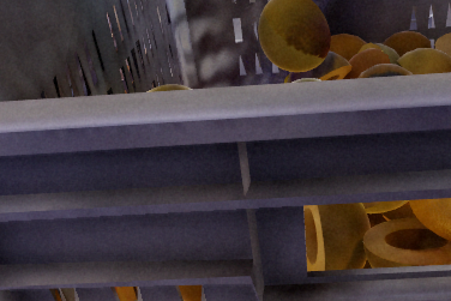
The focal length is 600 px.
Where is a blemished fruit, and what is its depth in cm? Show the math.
Position in the image: (298, 17)
Edge pixels: (262, 47), (324, 16)
Span in pixels = sqrt((324 - 262)^2 + (47 - 16)^2) = 69 px
Real span: about 4.1 cm
Distance = focal length * real span / span in pixels = 600 * 4.1 / 69 = 35.7 cm
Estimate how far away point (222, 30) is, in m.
0.604
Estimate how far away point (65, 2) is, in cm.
31.4
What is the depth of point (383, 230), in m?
0.299
